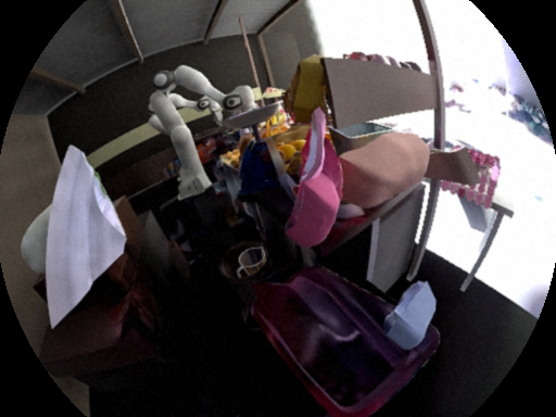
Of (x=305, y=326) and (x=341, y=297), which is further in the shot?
(x=341, y=297)

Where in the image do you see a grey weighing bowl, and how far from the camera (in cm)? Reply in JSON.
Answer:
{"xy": [235, 122], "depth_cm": 66.8}

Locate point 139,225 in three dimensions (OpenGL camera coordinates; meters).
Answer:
(-0.884, -0.107, -1.025)

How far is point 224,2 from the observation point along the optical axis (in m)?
1.003

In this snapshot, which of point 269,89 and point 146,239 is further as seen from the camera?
point 269,89

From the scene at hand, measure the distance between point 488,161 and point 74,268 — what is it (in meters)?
1.554

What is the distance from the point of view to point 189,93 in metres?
2.073

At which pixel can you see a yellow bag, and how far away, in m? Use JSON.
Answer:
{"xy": [298, 108], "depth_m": 0.392}

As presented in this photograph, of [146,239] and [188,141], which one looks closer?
[188,141]

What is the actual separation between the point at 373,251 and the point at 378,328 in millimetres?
344

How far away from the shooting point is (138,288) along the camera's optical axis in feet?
2.372

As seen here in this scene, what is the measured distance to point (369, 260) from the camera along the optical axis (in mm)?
635

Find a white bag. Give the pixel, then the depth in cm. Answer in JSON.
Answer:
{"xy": [77, 230], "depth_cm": 31.2}

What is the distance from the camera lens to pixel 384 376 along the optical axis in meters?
0.227

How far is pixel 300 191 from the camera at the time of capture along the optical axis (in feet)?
1.263

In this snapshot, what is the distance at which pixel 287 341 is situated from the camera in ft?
1.073

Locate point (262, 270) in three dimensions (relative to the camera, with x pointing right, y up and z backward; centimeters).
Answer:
(-8.2, -32.3, -97.3)

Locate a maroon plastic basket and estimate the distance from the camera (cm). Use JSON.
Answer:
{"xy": [336, 352], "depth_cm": 30.0}

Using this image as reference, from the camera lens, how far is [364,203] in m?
0.499

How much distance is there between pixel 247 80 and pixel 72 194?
2713 mm

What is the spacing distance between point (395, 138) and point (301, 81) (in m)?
0.327

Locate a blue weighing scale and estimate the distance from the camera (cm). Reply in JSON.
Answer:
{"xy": [266, 168], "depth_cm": 80.5}
